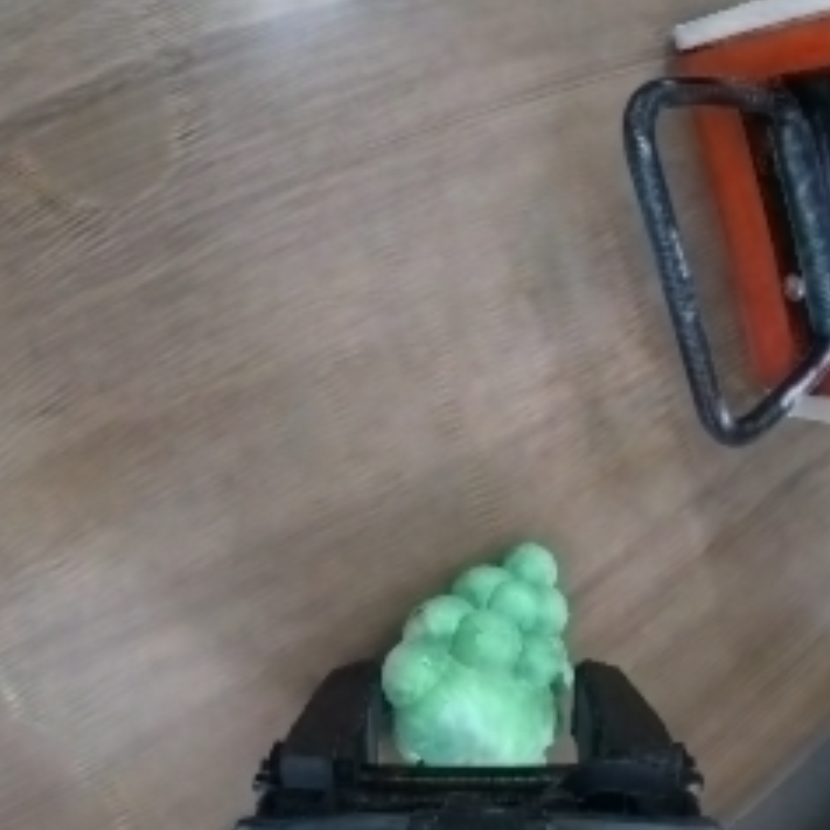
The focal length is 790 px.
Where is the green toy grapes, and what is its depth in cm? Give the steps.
Location: (495, 632)
Edge pixels: (382, 668), (563, 650)
Apparent size = √((563 − 382)² + (668 − 650)²) = 182 px
Physical size ≈ 4.7 cm
Distance from the camera = focal length × physical size / apparent size = 790 × 4.7 / 182 = 20.4 cm
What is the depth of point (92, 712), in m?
0.177
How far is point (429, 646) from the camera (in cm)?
19.2
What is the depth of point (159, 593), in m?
0.182
